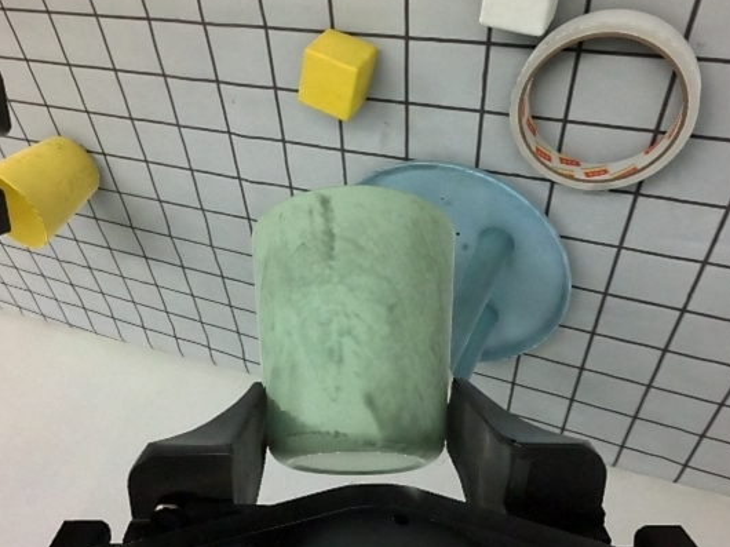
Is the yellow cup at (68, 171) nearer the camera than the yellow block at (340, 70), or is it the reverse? yellow block
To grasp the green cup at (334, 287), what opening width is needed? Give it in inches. 2.5
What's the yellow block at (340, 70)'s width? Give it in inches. 1.7
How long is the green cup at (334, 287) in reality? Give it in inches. 3.8
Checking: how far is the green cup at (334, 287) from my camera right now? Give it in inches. 7.1
